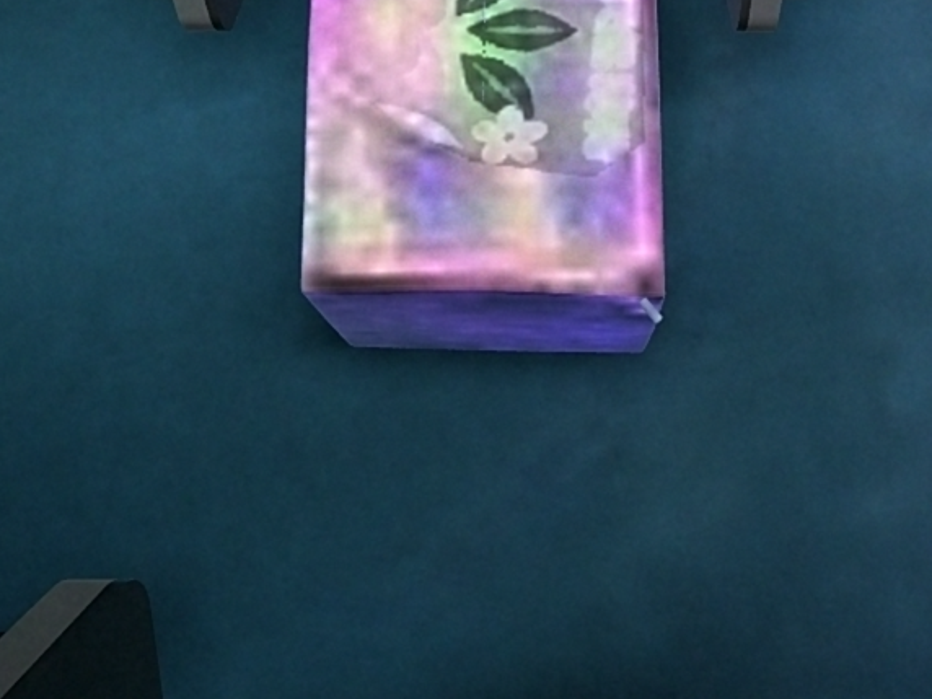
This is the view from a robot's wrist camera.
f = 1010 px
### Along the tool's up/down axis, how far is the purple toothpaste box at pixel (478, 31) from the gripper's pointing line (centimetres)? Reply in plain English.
Estimate: 6.4 cm up.

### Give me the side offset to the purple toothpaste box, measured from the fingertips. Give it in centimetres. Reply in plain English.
1.5 cm to the left to line up with the purple toothpaste box.

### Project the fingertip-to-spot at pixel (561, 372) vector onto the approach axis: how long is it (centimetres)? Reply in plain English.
About 8.0 cm, forward only.

